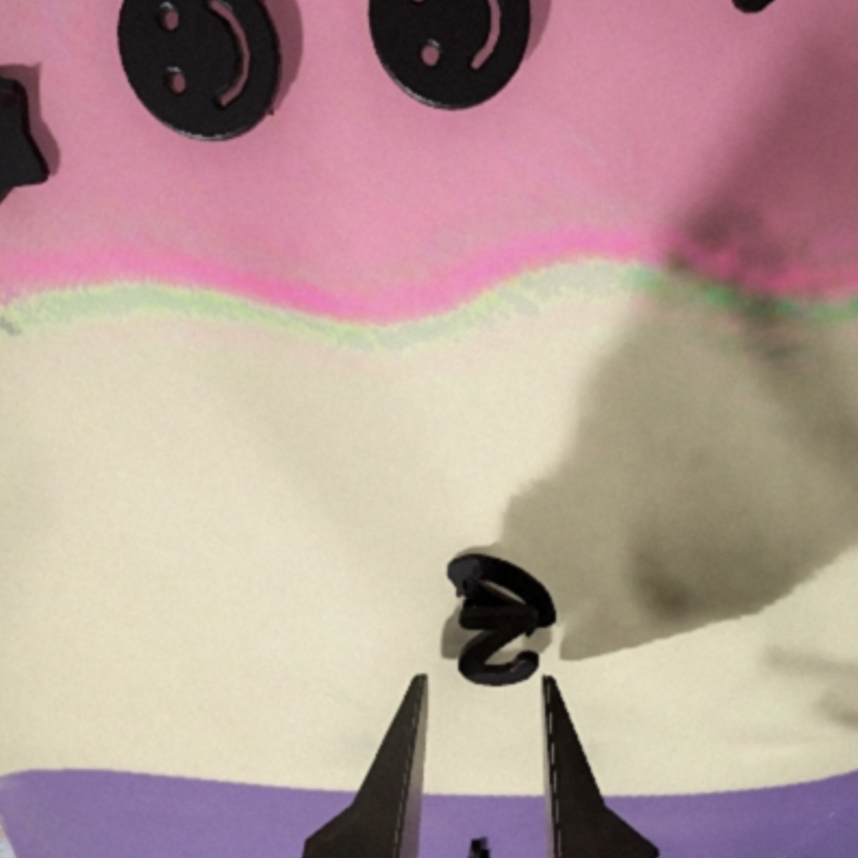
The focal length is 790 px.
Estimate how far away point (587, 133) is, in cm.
10.0
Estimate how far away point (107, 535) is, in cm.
12.8
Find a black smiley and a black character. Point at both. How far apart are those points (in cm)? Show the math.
Black smiley: pixel (140, 44), depth: about 9.2 cm
Black character: pixel (522, 620), depth: about 12.1 cm
Difference across the image: about 8.3 cm
Depth difference = 12.1 - 9.2 = 2.9 cm
Straight-line distance = sqrt(difference across the image^2 + depth difference^2) = sqrt(8.3^2 + 2.9^2) = 8.8 cm
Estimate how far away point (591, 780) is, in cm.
10.6
